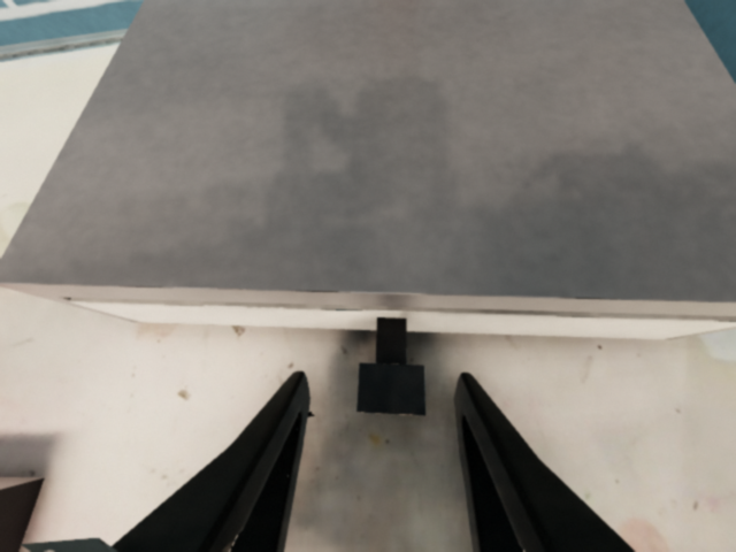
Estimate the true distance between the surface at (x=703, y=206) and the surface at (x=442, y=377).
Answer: They're about 95 mm apart.
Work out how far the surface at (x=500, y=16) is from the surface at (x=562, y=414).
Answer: They're about 159 mm apart.
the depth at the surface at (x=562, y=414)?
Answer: Somewhere near 110 mm.
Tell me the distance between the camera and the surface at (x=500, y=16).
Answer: I'd say 116 mm.
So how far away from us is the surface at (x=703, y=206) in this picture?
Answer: 81 mm or so.
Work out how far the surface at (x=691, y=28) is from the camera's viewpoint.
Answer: About 109 mm from the camera.
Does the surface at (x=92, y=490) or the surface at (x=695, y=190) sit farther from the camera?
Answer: The more distant is the surface at (x=92, y=490).
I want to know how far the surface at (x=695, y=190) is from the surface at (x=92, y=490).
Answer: About 224 mm apart.
